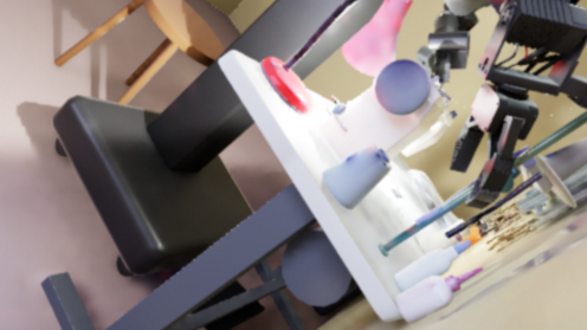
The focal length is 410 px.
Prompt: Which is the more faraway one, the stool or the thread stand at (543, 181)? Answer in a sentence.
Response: The stool is further away.

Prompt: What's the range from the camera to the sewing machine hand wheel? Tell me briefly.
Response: About 0.750 m from the camera.

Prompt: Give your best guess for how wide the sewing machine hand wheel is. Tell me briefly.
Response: Close to 0.099 m.

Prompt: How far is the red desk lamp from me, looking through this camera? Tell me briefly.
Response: Depth: 0.823 m.

